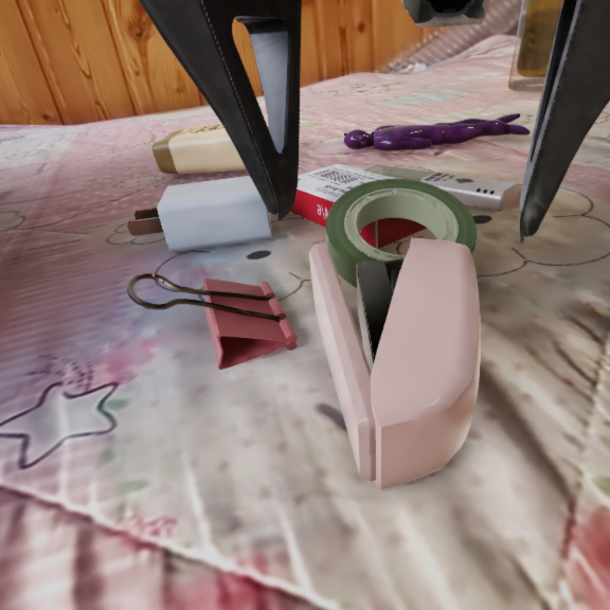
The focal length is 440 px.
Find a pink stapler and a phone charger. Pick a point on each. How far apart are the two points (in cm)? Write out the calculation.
Pink stapler: at (433, 312), depth ~ 8.7 cm
Phone charger: at (187, 223), depth ~ 17.3 cm
Gap across the image ~ 8.2 cm
Depth gap = 17.3 - 8.7 = 8.6 cm
Straight-line distance = sqrt(gap across the image**2 + depth gap**2) = sqrt(8.2**2 + 8.6**2) = 11.9 cm
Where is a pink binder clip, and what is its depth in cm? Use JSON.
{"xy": [255, 314], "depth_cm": 12.1}
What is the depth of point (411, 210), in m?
0.153
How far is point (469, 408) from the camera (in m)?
0.077
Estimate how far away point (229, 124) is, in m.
0.128
